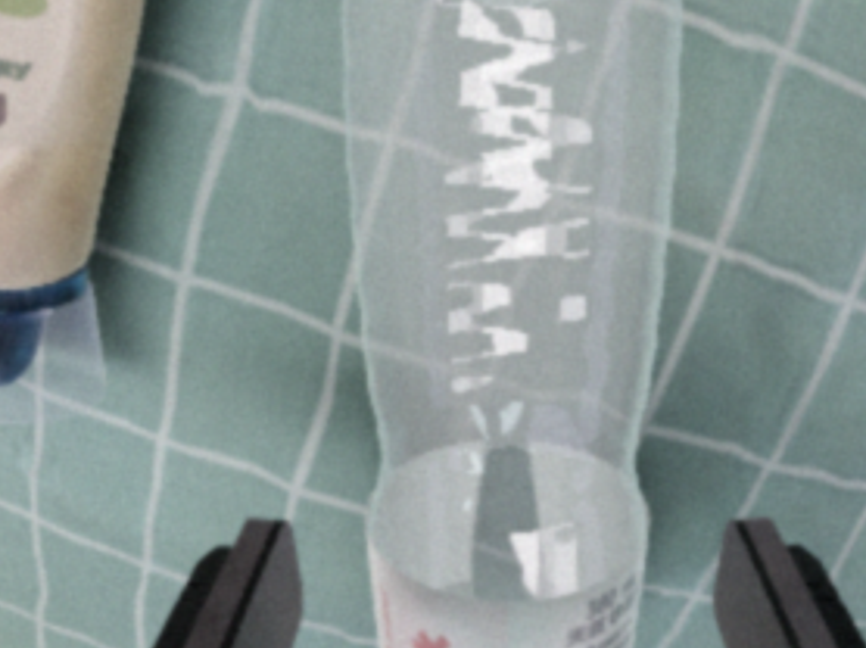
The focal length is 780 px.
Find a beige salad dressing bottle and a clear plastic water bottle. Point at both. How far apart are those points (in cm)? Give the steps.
Beige salad dressing bottle: pixel (32, 42), depth ~ 12.0 cm
Clear plastic water bottle: pixel (531, 334), depth ~ 11.8 cm
Gap across the image ~ 10.4 cm
Depth gap = 12.0 - 11.8 = 0.2 cm
Total distance = sqrt(gap across the image**2 + depth gap**2) = sqrt(10.4**2 + 0.2**2) = 10.4 cm
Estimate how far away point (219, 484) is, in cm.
19.4
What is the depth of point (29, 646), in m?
0.217
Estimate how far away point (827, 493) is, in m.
0.194
